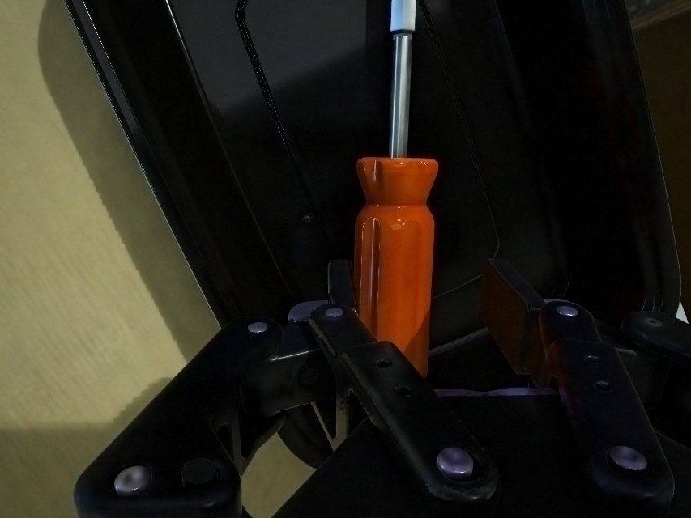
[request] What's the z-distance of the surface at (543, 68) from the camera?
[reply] about 17.9 cm
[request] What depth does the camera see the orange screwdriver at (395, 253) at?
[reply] about 17.3 cm
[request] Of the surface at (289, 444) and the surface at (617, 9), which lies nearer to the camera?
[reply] the surface at (617, 9)
